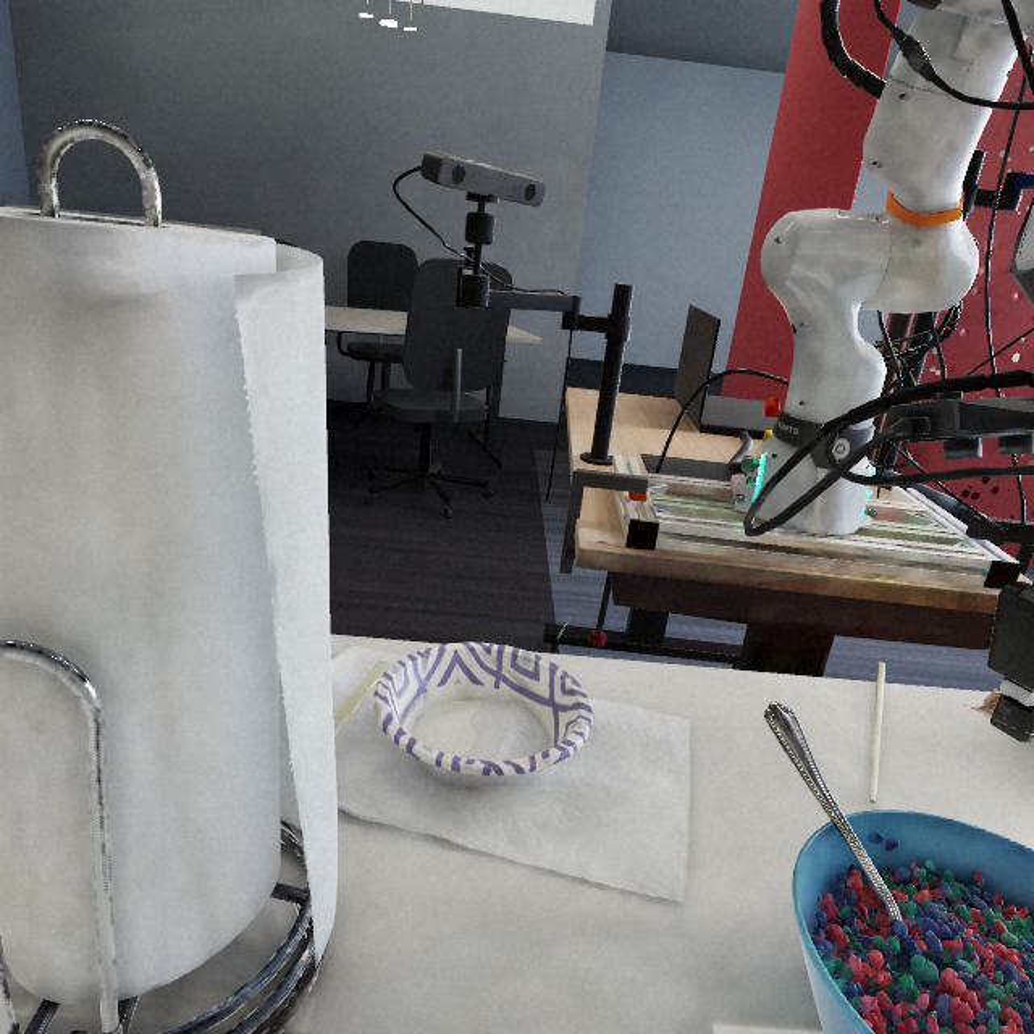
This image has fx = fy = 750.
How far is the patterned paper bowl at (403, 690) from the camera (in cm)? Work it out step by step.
True size ≈ 14.6 cm
Opposite edges: (374, 714), (594, 714)
Size in pixels = 594 − 374 = 220 px
Distance = focal length × true size / size in pixels = 750 × 14.6 / 220 = 49.8 cm
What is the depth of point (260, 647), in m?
0.290
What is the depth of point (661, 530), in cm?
96.5
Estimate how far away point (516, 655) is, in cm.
57.1
